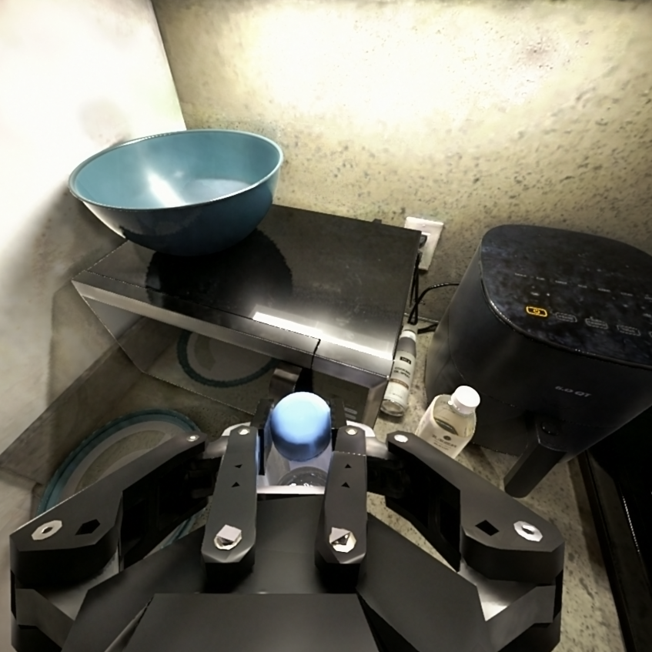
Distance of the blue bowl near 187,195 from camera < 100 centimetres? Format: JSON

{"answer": true}

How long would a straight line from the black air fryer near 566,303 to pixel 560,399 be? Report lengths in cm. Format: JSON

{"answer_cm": 12.7}

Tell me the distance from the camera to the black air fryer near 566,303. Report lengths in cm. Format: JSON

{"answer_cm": 39.7}

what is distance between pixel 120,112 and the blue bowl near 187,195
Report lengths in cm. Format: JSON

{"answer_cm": 15.6}

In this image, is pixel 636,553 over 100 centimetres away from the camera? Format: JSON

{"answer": false}

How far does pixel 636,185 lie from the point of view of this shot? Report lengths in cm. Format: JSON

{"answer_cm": 44.5}

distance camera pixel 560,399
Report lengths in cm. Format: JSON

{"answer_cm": 41.9}

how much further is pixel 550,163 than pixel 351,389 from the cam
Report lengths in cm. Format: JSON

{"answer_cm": 8.5}

